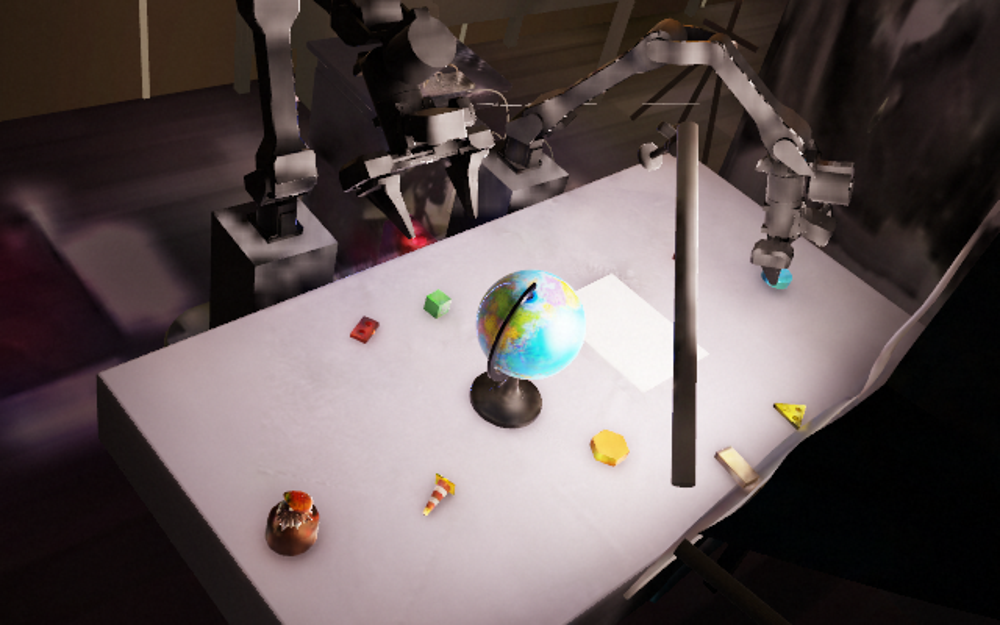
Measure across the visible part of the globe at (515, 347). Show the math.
Actual span ≈ 12.2 cm
Opposite edges: (479, 345), (577, 353)
Span in the image = √((577 − 479)² + (353 − 345)²) = 98 px
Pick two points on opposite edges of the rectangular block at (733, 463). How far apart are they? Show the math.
Actual span ≈ 6.1 cm
Opposite edges: (721, 450), (752, 484)
Span in the image = √((752 − 721)² + (484 − 450)²) = 46 px
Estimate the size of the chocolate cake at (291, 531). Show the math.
Actual span ≈ 7.5 cm
Opposite edges: (287, 555), (298, 490)
Span in the image = √((298 − 287)² + (555 − 490)²) = 66 px
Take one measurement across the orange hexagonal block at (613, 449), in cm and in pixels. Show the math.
Actual span ≈ 5.2 cm
Opposite edges: (590, 440), (627, 455)
Span in the image = √((627 − 590)² + (455 − 440)²) = 40 px
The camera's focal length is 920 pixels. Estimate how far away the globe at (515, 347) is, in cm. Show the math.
Distance = focal length × actual span / span in the image = 920 × 12.2 / 98 = 114.5 cm
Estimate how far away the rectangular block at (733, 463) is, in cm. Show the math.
Distance = focal length × actual span / span in the image = 920 × 6.1 / 46 = 122.0 cm
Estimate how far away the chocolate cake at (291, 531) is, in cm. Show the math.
Distance = focal length × actual span / span in the image = 920 × 7.5 / 66 = 104.5 cm
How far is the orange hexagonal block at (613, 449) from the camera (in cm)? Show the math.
Distance = focal length × actual span / span in the image = 920 × 5.2 / 40 = 119.6 cm
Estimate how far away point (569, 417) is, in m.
1.27
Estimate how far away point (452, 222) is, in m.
1.81
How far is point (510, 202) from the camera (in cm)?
165.5
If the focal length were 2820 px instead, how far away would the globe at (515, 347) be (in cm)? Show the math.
Distance = focal length × actual span / span in the image = 2820 × 12.2 / 98 = 351.1 cm
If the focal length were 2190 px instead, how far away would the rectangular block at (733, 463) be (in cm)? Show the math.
Distance = focal length × actual span / span in the image = 2190 × 6.1 / 46 = 290.4 cm
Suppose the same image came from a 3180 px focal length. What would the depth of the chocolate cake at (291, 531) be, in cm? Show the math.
Distance = focal length × actual span / span in the image = 3180 × 7.5 / 66 = 361.4 cm
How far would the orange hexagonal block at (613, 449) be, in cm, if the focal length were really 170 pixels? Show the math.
Distance = focal length × actual span / span in the image = 170 × 5.2 / 40 = 22.1 cm
